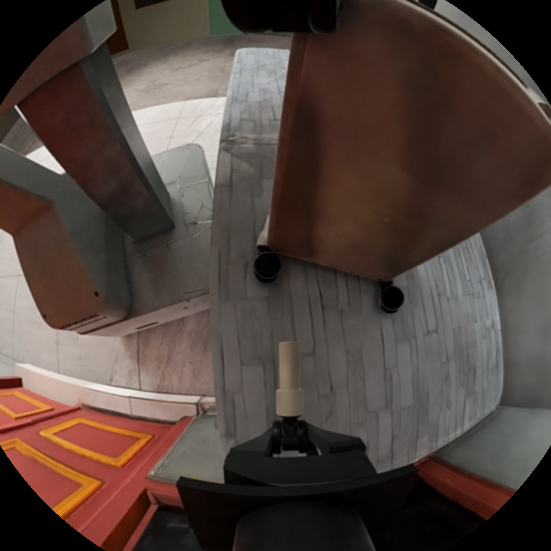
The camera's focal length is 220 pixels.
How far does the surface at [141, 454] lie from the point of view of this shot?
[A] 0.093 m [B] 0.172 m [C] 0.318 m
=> C
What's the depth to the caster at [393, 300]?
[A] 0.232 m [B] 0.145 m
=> A
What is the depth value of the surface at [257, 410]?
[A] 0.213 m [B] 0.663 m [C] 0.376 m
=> A
